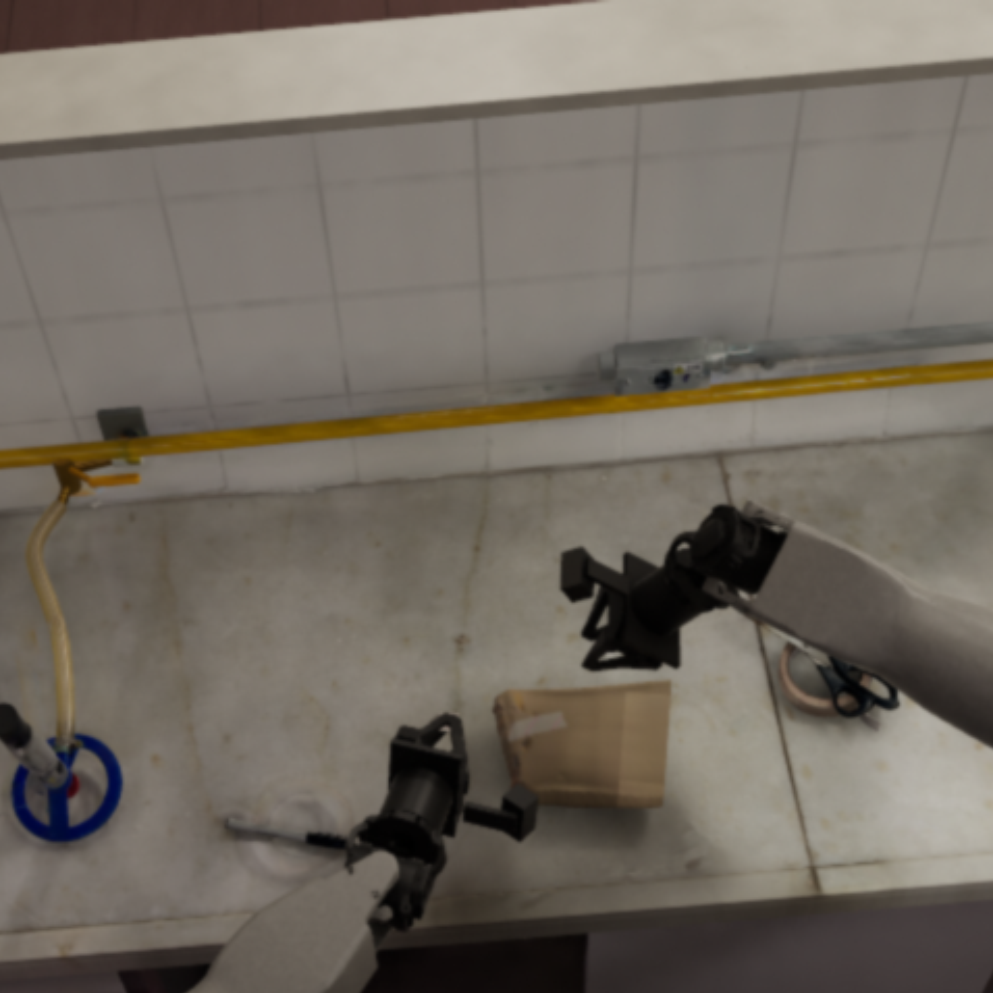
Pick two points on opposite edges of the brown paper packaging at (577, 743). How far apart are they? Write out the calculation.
True size ≈ 16.6 cm
Endpoints: (501, 743), (666, 743)
Apparent size = 666 − 501 = 165 px
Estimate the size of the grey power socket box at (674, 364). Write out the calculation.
True size ≈ 13.9 cm
Endpoints: (596, 371), (724, 360)
Apparent size = √((724 − 596)² + (371 − 360)²) = 128 px
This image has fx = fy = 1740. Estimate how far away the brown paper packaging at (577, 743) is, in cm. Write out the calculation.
Distance from the camera = focal length × true size / apparent size = 1740 × 16.6 / 165 = 175.1 cm
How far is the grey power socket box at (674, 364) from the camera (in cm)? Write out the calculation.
Distance from the camera = focal length × true size / apparent size = 1740 × 13.9 / 128 = 189.0 cm
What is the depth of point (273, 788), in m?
1.811
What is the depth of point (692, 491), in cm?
201.5
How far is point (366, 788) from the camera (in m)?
1.804
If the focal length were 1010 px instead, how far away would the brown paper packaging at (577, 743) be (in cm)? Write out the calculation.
Distance from the camera = focal length × true size / apparent size = 1010 × 16.6 / 165 = 101.6 cm
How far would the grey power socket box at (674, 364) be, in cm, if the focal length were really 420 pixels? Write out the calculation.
Distance from the camera = focal length × true size / apparent size = 420 × 13.9 / 128 = 45.6 cm
